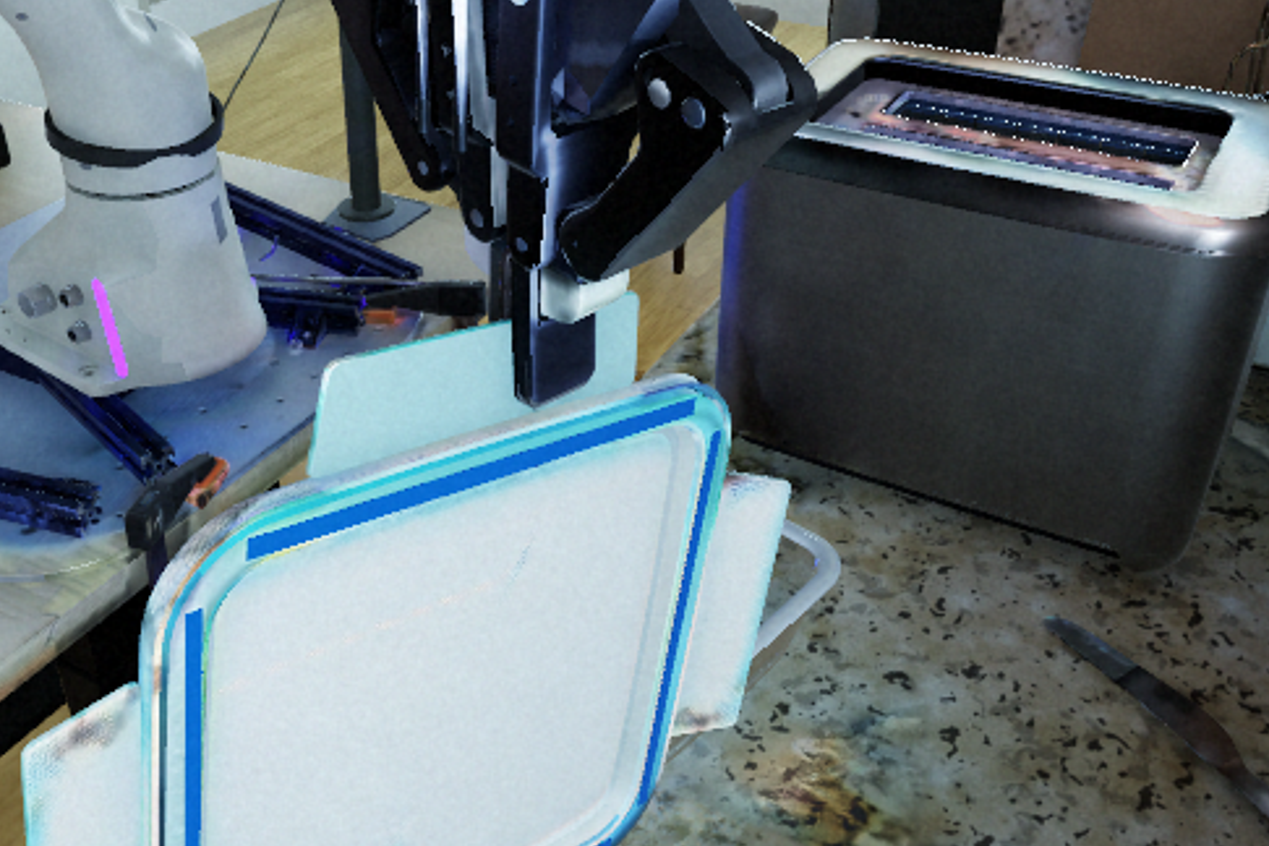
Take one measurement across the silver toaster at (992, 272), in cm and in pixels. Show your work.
Real size ≈ 25.1 cm
Edges: (921, 498), (1059, 65)
Size in pixels = sqrt((1059 - 921)^2 + (498 - 65)^2) = 454 px
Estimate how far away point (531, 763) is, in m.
0.39
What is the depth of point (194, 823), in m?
0.30
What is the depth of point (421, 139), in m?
0.31
